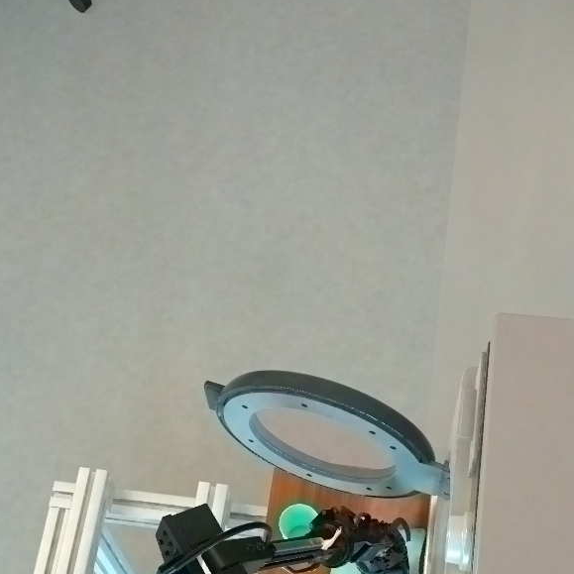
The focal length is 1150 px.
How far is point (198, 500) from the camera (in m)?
1.425
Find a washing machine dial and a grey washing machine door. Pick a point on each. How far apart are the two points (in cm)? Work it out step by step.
Washing machine dial: pixel (461, 537), depth ~ 95.2 cm
Grey washing machine door: pixel (325, 434), depth ~ 122.9 cm
Offset in the image plane ~ 12.5 cm
Depth offset = 122.9 - 95.2 = 27.7 cm
Distance = sqrt(offset in the image plane**2 + depth offset**2) = sqrt(12.5**2 + 27.7**2) = 30.4 cm
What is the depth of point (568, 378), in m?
0.965
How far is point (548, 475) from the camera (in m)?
0.931
